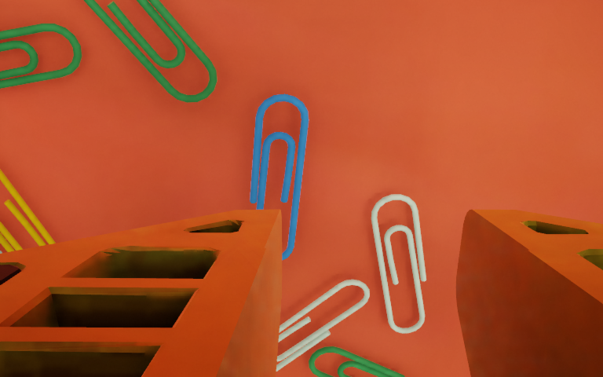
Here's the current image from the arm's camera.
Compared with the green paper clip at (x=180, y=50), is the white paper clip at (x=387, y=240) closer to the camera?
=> No
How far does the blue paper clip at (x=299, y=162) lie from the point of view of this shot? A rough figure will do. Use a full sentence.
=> The distance from the camera to the blue paper clip at (x=299, y=162) is 12 centimeters.
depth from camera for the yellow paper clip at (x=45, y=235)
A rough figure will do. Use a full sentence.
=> The distance between the lens and the yellow paper clip at (x=45, y=235) is 13 centimeters.
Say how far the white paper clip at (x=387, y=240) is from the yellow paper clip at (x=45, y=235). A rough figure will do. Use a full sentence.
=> The segment joining the white paper clip at (x=387, y=240) and the yellow paper clip at (x=45, y=235) has a length of 6 centimeters.
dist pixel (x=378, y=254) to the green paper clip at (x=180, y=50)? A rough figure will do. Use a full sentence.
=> The actual distance between pixel (x=378, y=254) and the green paper clip at (x=180, y=50) is close to 5 centimeters.
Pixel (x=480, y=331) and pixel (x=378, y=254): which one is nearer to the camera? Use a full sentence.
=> When pixel (x=480, y=331) and pixel (x=378, y=254) are compared by distance to the camera, the closer is pixel (x=480, y=331).
